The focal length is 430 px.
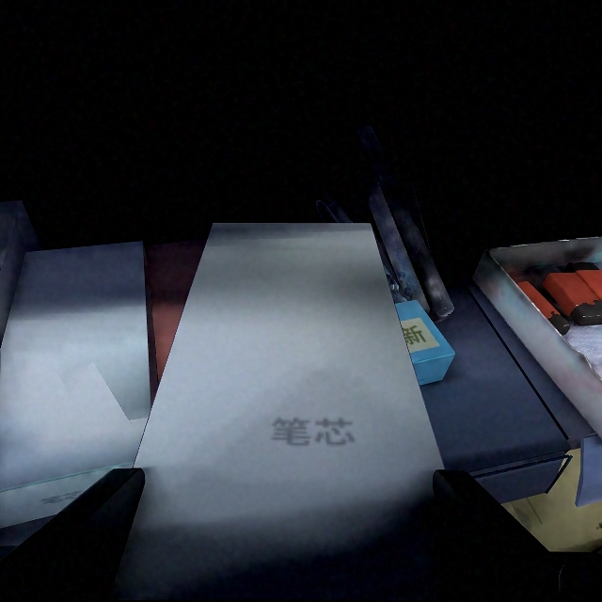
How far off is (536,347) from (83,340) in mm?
253

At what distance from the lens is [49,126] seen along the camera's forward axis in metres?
0.38

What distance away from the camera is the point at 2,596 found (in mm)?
52

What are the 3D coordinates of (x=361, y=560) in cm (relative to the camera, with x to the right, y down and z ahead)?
(1.1, 4.8, 8.0)

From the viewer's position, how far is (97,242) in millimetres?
312

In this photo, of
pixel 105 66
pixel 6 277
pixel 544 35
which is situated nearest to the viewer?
pixel 6 277

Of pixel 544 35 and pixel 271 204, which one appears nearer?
pixel 271 204

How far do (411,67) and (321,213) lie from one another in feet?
0.61

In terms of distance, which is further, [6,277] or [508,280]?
[508,280]

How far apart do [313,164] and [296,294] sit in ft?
1.01

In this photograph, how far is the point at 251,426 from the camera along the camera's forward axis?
0.10m

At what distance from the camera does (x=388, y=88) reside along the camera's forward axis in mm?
407

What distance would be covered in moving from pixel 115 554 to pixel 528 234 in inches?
14.87

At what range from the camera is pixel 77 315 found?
0.22 m

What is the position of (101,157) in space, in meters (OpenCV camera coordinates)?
(-0.185, -0.133, 0.400)

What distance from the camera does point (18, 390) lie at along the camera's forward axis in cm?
18.6

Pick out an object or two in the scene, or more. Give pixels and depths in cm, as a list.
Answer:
- red black block [574, 304]: 28.4 cm

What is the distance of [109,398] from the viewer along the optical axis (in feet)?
0.61
